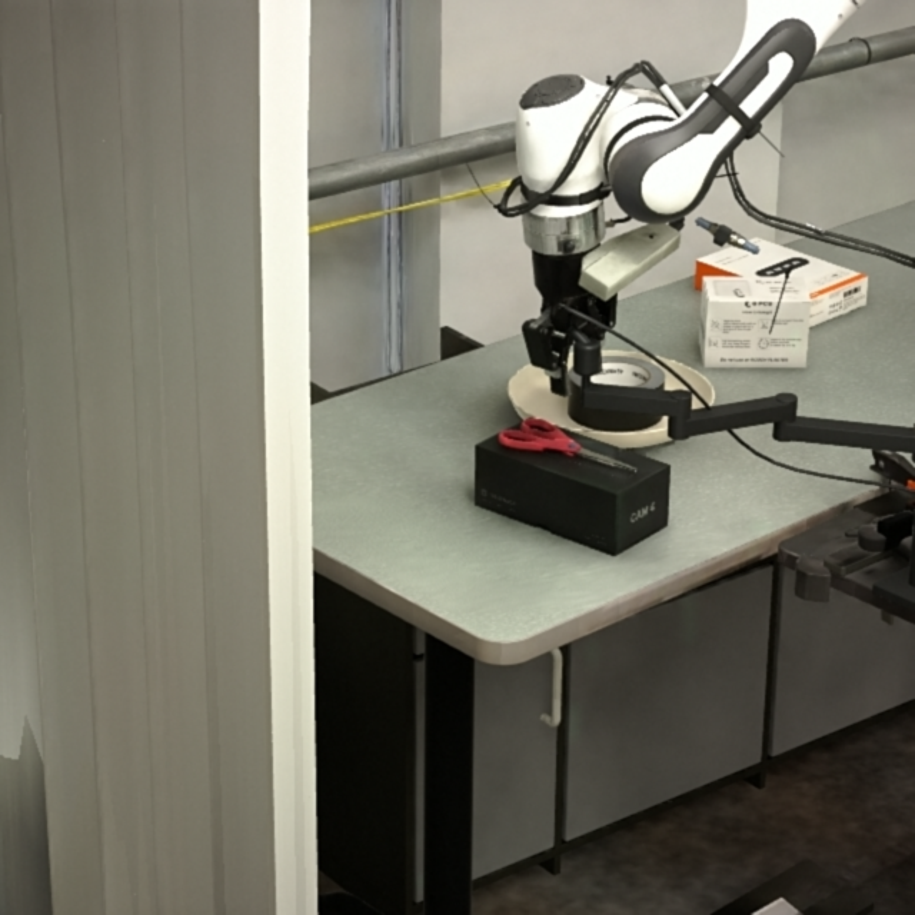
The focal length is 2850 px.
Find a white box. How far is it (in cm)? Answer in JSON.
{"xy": [755, 299], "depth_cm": 356.5}
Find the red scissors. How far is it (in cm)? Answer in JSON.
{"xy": [552, 436], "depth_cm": 319.8}
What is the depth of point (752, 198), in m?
4.330
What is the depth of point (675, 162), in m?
2.890
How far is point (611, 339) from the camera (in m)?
3.680
